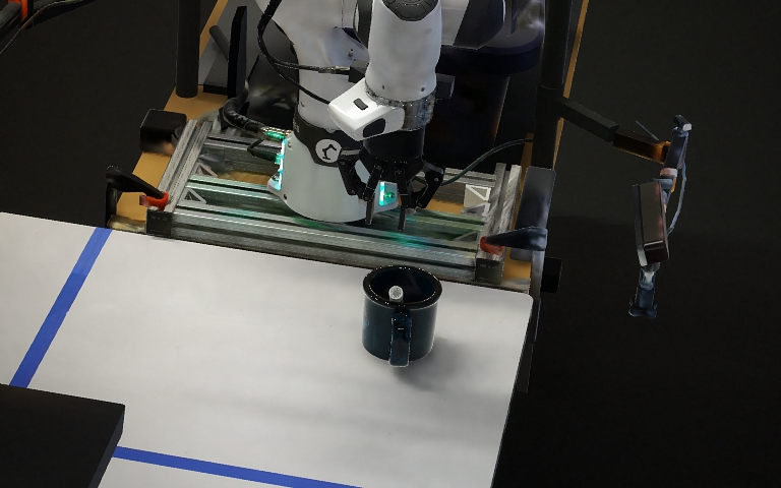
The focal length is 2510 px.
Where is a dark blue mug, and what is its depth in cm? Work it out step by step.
Position in the image: (396, 328)
Edges: (363, 314), (437, 316)
Size in the image = sqrt((437 - 363)^2 + (316 - 314)^2) = 74 px
Actual size ≈ 9.8 cm
Distance from the camera = focal length * actual size / size in the image = 2510 * 9.8 / 74 = 332.4 cm
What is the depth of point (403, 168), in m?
3.156
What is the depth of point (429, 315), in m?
3.305
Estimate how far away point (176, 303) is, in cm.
340.6
